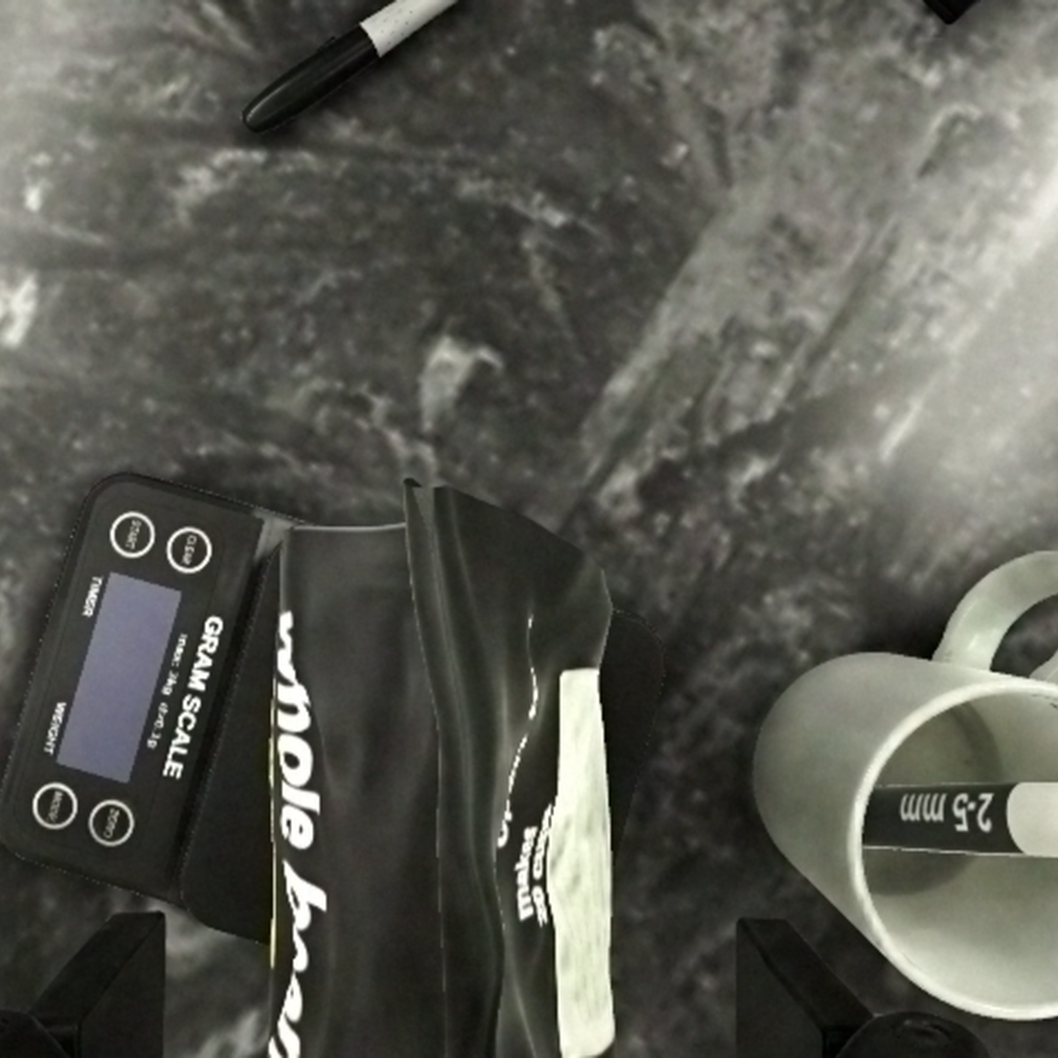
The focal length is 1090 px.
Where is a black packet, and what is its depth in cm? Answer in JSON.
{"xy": [419, 843], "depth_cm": 17.2}
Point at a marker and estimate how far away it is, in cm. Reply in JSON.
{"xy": [391, 20], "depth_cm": 35.8}
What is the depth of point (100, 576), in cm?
35.2
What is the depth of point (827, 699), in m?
0.317
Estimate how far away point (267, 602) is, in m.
0.336
